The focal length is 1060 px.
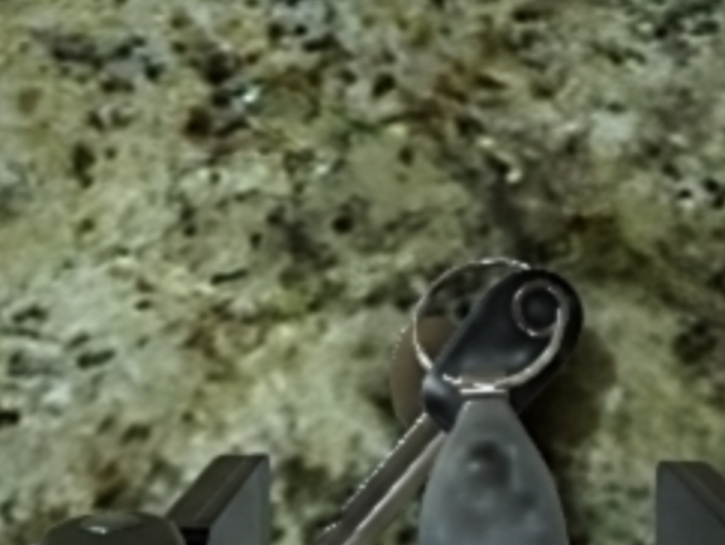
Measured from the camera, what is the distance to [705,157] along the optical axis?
7.84 inches

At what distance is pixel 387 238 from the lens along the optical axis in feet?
0.649

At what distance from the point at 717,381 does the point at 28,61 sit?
14.7cm

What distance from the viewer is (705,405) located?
18.3 centimetres

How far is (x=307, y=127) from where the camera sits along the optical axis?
0.677 ft

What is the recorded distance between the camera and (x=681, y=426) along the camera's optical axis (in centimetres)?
18.2

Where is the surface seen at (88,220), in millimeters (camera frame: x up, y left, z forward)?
(10, 51, 203)

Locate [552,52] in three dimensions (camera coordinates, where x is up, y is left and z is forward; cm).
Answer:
(4.4, -3.8, 20.9)

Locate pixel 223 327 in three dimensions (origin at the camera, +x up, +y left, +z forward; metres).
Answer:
(-0.010, 0.025, 0.194)

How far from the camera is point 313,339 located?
0.192 meters

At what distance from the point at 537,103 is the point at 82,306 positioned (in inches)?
3.70

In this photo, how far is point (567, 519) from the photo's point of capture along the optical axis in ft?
0.586

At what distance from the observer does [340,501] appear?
0.182 metres

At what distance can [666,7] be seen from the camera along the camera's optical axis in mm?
211

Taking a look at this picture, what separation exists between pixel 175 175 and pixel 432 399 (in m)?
0.067

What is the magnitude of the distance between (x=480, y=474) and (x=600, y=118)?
75 millimetres
